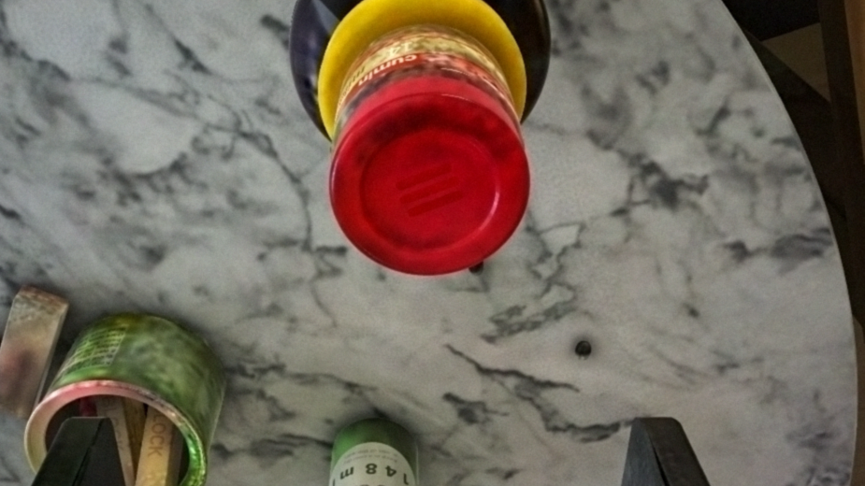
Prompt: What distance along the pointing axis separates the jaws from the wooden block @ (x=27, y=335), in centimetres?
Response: About 25.4 centimetres along the axis.

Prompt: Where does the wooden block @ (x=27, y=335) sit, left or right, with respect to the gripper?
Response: left

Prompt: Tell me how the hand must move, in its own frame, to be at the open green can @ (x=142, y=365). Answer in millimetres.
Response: Go 115 millimetres to the left, 157 millimetres down and 225 millimetres forward.

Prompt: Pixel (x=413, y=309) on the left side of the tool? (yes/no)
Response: No.

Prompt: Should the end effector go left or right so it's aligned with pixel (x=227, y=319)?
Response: Left, that's it.

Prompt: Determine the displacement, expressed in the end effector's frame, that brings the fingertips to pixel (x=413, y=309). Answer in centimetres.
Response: In the end effector's own frame, reaching pixel (x=413, y=309) takes a move of 1.7 centimetres to the right, 15.0 centimetres down and 26.6 centimetres forward.

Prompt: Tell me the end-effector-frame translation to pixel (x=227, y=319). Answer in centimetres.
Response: The fingertips will meet pixel (x=227, y=319) after a gripper-frame move of 8.1 centimetres to the left, 15.7 centimetres down and 26.7 centimetres forward.

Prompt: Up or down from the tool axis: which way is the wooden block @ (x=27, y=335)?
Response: Move down.

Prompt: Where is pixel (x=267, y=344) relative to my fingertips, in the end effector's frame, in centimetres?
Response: Measured from the fingertips in gripper coordinates, pixel (x=267, y=344) lies 6.1 centimetres to the left, 17.3 centimetres down and 26.7 centimetres forward.

